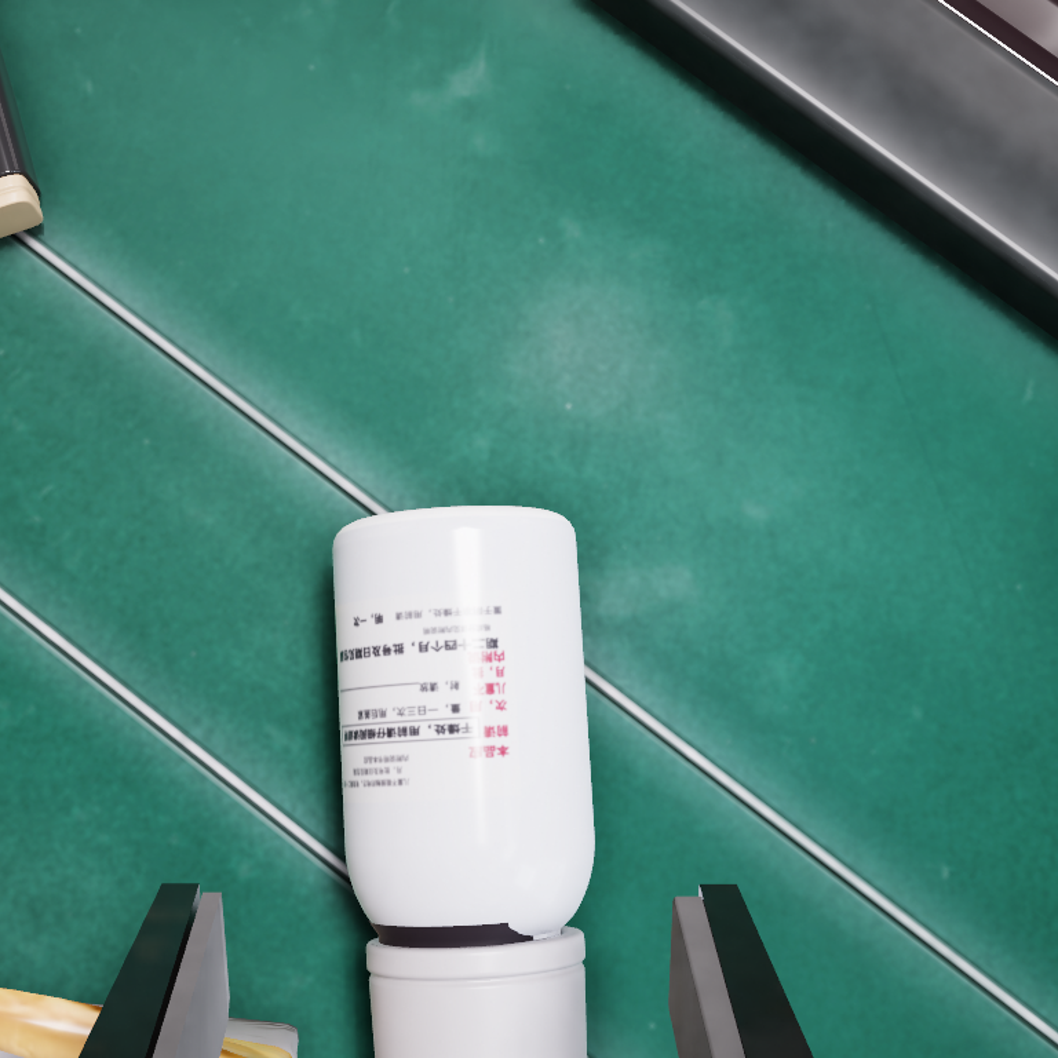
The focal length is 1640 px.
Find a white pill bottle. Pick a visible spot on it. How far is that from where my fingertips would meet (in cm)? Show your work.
Where the fingertips would meet: at (449, 950), depth ~ 17.9 cm
White pill bottle: at (448, 830), depth ~ 21.3 cm
Ahead = object depth - fingertip depth = 21.3 - 17.9 = 3.4 cm
Right of the fingertips ~ 0.0 cm
Down from the fingertips ~ -0.7 cm
Straight-line distance = sqrt(ahead**2 + right**2 + down**2) = sqrt(3.4**2 + 0.0**2 + (-0.7)**2) = 3.5 cm
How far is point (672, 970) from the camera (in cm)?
17.6
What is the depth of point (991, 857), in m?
0.247
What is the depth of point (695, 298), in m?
0.259
